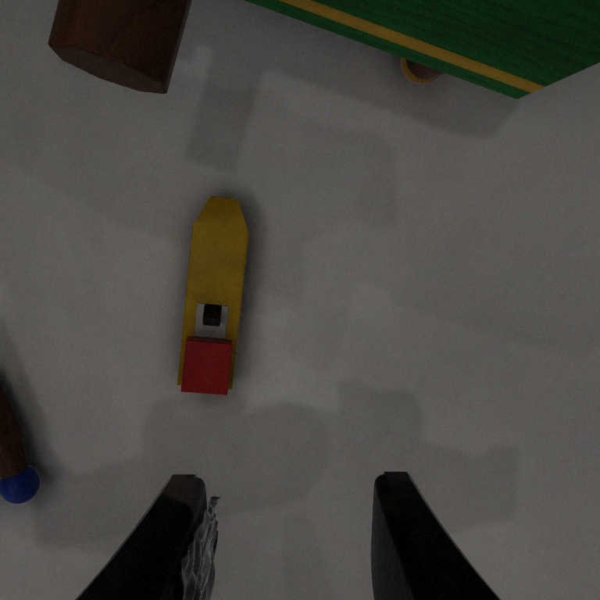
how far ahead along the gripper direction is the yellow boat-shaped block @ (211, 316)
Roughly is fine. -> 6 centimeters
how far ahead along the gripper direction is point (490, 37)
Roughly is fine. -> 3 centimeters
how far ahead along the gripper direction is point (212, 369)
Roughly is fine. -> 6 centimeters
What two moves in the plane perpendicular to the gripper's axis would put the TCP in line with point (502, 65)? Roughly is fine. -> right by 4 centimeters; up by 8 centimeters
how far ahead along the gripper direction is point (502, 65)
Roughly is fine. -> 4 centimeters
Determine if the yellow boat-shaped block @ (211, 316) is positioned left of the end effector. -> yes
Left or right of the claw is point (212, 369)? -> left
